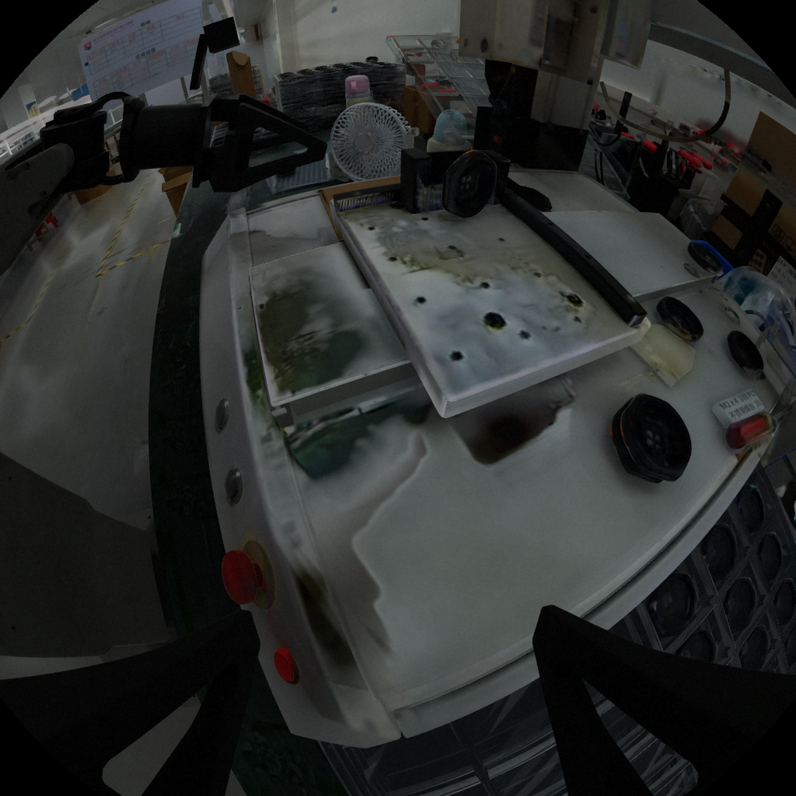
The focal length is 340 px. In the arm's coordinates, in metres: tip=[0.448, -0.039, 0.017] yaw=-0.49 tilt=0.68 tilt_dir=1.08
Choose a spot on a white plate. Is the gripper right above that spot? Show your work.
White plate: pixel (446, 276)
Going straight down, the gripper lands at: (395, 614)
Gap right in the picture ≈ 0.028 m
Gap up in the picture ≈ 0.168 m
Picture right, in the arm's axes = (cos(yaw), sin(yaw)) = (cos(-0.49), sin(-0.49)) = (0.882, -0.471)
Picture up, in the arm's axes = (-sin(yaw), cos(yaw)) = (0.471, 0.882)
Move = gap right × picture right + gap up × picture up = 0.028 × (0.882, -0.471) + 0.168 × (0.471, 0.882) = (0.104, 0.135) m
New position = tip + move = (0.448, -0.039) + (0.104, 0.135) = (0.552, 0.096) m
Length of the move = √(0.104² + 0.135²) = 0.170 m
Lined up (within 0.02 m)? 0.170 ≥ 0.02, so no
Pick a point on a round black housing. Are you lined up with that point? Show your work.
Round black housing: pixel (650, 433)
Going straight down, the gripper lands at: (395, 614)
Gap right in the picture ≈ 0.145 m
Gap up in the picture ≈ 0.079 m
Picture right, in the arm's axes = (cos(yaw), sin(yaw)) = (cos(-0.49), sin(-0.49)) = (0.882, -0.471)
Picture up, in the arm's axes = (-sin(yaw), cos(yaw)) = (0.471, 0.882)
Move = gap right × picture right + gap up × picture up = 0.145 × (0.882, -0.471) + 0.079 × (0.471, 0.882) = (0.165, 0.001) m
New position = tip + move = (0.448, -0.039) + (0.165, 0.001) = (0.613, -0.038) m
Length of the move = √(0.165² + 0.001²) = 0.165 m
Lined up (within 0.02 m)? 0.165 ≥ 0.02, so no
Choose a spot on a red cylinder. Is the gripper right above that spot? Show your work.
Red cylinder: pixel (757, 431)
Going straight down, the gripper lands at: (395, 614)
Gap right in the picture ≈ 0.266 m
Gap up in the picture ≈ 0.073 m
Picture right, in the arm's axes = (cos(yaw), sin(yaw)) = (cos(-0.49), sin(-0.49)) = (0.882, -0.471)
Picture up, in the arm's axes = (-sin(yaw), cos(yaw)) = (0.471, 0.882)
Move = gap right × picture right + gap up × picture up = 0.266 × (0.882, -0.471) + 0.073 × (0.471, 0.882) = (0.269, -0.061) m
New position = tip + move = (0.448, -0.039) + (0.269, -0.061) = (0.717, -0.100) m
Length of the move = √(0.269² + (-0.061)²) = 0.276 m
Lined up (within 0.02 m)? 0.276 ≥ 0.02, so no
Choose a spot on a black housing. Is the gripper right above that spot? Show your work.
Black housing: pixel (684, 317)
Going straight down, the gripper lands at: (395, 614)
Gap right in the picture ≈ 0.261 m
Gap up in the picture ≈ 0.196 m
Picture right, in the arm's axes = (cos(yaw), sin(yaw)) = (cos(-0.49), sin(-0.49)) = (0.882, -0.471)
Picture up, in the arm's axes = (-sin(yaw), cos(yaw)) = (0.471, 0.882)
Move = gap right × picture right + gap up × picture up = 0.261 × (0.882, -0.471) + 0.196 × (0.471, 0.882) = (0.323, 0.050) m
New position = tip + move = (0.448, -0.039) + (0.323, 0.050) = (0.771, 0.011) m
Length of the move = √(0.323² + 0.050²) = 0.327 m
Lined up (within 0.02 m)? 0.327 ≥ 0.02, so no
